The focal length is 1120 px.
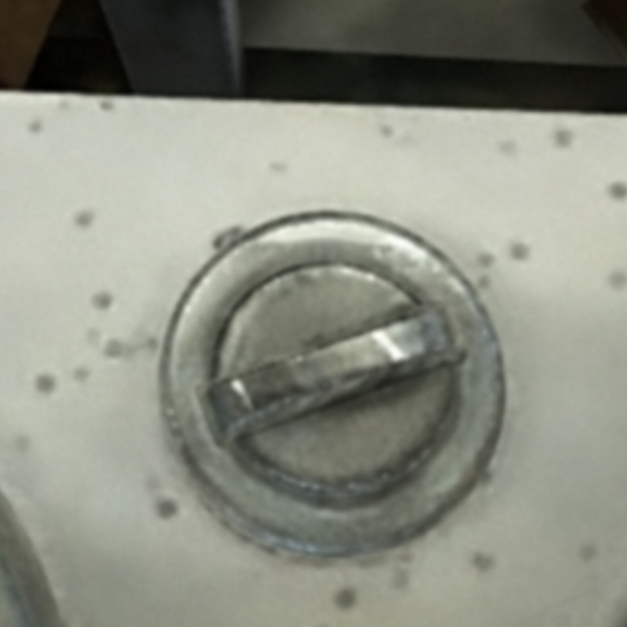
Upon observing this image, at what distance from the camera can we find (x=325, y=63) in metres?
0.729

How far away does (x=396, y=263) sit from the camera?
17.9 centimetres

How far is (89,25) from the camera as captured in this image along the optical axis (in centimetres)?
77.8

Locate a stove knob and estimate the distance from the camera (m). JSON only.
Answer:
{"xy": [380, 363], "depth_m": 0.163}

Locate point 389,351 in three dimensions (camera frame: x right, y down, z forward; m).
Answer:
(0.010, 0.005, 0.163)

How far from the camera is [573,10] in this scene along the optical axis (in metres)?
0.789

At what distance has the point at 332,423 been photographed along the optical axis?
0.171 meters

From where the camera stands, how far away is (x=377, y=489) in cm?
17.5

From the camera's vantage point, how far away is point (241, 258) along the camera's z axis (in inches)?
7.07

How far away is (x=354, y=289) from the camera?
0.173 metres
